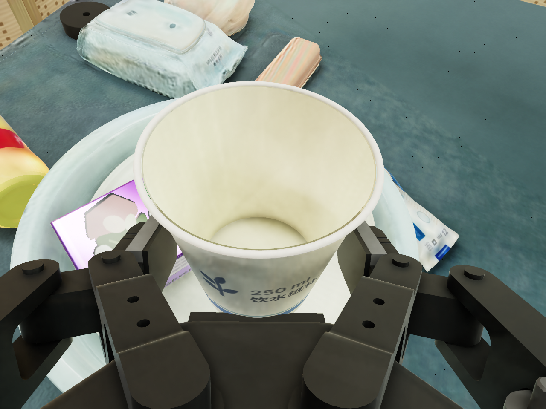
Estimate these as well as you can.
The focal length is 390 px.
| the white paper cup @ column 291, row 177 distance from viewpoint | 169 mm. |
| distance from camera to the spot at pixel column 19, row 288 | 93 mm. |
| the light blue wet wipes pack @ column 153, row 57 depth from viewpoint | 430 mm. |
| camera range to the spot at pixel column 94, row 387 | 67 mm. |
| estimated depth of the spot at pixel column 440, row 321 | 107 mm. |
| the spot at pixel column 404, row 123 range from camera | 465 mm. |
